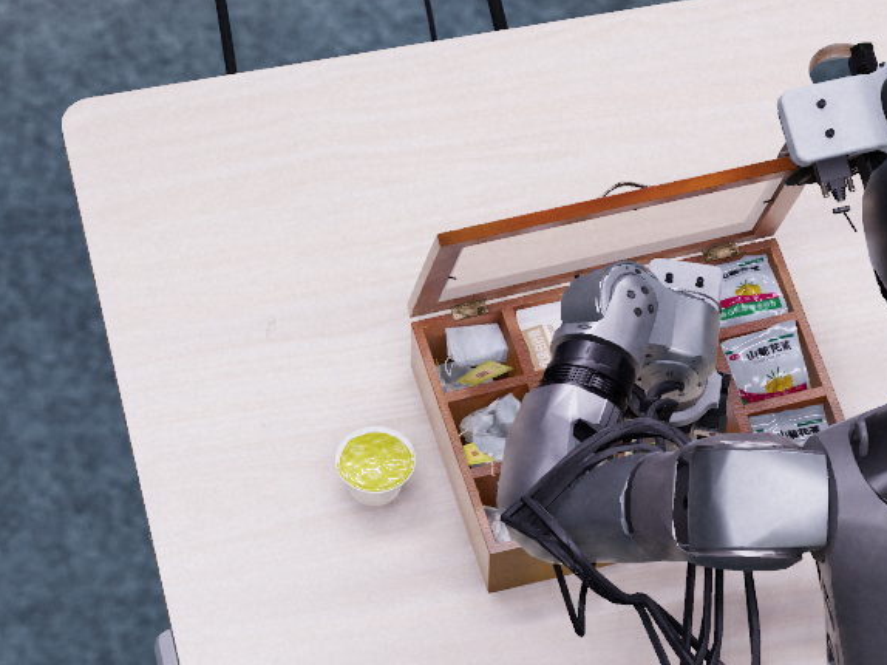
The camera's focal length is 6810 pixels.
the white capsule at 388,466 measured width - 0.05 metres.
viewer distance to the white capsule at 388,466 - 4.54 metres.
